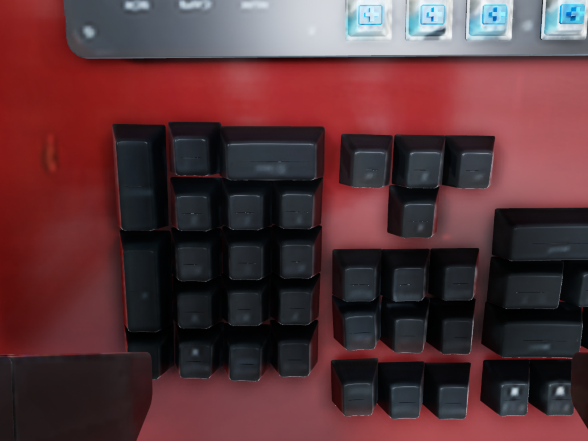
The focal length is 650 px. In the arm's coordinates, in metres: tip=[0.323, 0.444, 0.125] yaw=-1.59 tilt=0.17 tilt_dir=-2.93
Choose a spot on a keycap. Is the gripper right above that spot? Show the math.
Keycap: pixel (518, 233)
Spot straight below the gripper: (331, 211)
Offset right in the image ≈ 0.066 m
Offset up in the image ≈ -0.006 m
Image right, in the arm's axes = (cos(yaw), sin(yaw)) = (cos(-1.59), sin(-1.59)) = (-0.019, -1.000)
Image up, in the arm's axes = (-sin(yaw), cos(yaw)) = (1.000, -0.019)
Move = offset right × image right + offset up × image up = 0.066 × (-0.019, -1.000) + (-0.006) × (1.000, -0.019) = (-0.007, -0.066) m
Target = tip + move = (0.323, 0.444) + (-0.007, -0.066) = (0.316, 0.378) m
Distance to move = √((-0.007)² + (-0.066)²) = 0.066 m
Lined up (within 0.02 m)? 0.066 ≥ 0.02, so no
